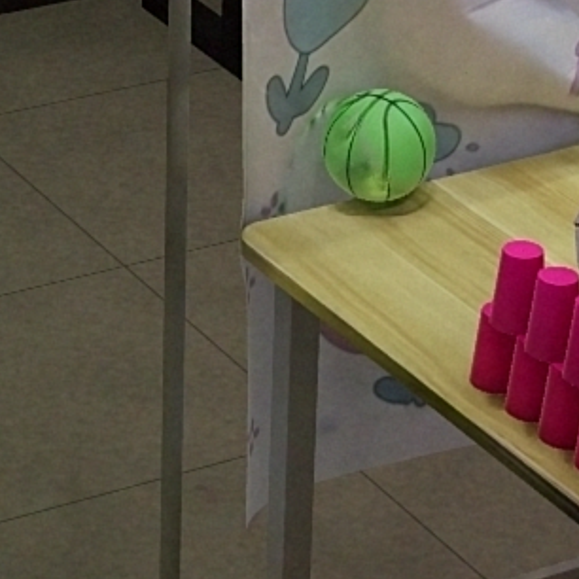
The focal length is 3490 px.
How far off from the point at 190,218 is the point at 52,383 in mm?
589

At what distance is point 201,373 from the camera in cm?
520.2

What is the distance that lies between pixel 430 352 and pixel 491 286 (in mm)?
173

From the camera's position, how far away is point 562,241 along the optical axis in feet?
13.055

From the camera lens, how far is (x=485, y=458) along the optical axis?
500.5cm

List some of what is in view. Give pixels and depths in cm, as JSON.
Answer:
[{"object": "green ball", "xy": [383, 154], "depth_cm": 397.2}]

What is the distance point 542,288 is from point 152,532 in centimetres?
139.3

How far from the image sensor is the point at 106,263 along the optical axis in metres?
5.508

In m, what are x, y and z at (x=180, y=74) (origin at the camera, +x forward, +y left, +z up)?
(3.911, 0.122, 0.241)

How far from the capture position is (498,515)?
4868mm

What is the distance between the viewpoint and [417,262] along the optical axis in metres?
3.922

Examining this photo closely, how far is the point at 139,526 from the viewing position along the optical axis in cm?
481.2

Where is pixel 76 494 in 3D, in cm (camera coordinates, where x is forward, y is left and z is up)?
(488.3, 29.8, -28.7)

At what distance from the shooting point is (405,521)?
190.82 inches

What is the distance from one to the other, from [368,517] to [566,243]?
0.974 metres
